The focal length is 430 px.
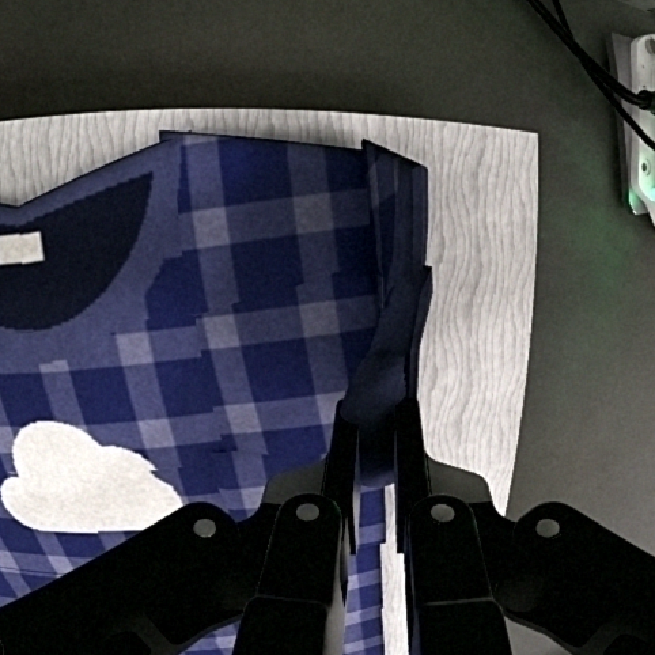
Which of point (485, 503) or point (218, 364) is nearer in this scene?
point (485, 503)

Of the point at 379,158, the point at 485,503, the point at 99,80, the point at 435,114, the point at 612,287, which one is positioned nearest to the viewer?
the point at 485,503

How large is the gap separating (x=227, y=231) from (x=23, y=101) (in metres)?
0.19

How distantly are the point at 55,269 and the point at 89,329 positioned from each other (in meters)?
0.03

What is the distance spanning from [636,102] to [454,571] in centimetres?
33.3

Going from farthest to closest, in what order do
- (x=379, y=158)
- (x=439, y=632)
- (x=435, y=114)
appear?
(x=435, y=114), (x=379, y=158), (x=439, y=632)

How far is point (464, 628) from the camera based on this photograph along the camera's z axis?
0.05 metres

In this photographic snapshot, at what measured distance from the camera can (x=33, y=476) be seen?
0.17 m

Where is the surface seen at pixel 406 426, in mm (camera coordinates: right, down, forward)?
(18, 24, 99)

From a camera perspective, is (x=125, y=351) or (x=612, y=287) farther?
(x=612, y=287)

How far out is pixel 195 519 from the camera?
73 millimetres

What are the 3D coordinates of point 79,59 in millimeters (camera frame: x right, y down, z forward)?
(-165, -157, 202)

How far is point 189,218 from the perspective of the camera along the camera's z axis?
6.16 inches

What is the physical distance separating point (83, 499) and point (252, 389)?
4.28 inches

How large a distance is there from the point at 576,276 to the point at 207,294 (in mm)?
317

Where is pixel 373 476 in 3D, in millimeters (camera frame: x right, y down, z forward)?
(11, 40, 109)

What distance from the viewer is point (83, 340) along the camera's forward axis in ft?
0.53

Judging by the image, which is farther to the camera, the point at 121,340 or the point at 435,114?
the point at 435,114

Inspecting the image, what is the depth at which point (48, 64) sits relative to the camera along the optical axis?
197 mm

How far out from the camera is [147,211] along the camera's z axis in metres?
0.15

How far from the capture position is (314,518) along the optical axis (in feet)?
0.24

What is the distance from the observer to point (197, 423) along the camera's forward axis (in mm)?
182

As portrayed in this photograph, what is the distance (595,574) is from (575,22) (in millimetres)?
416
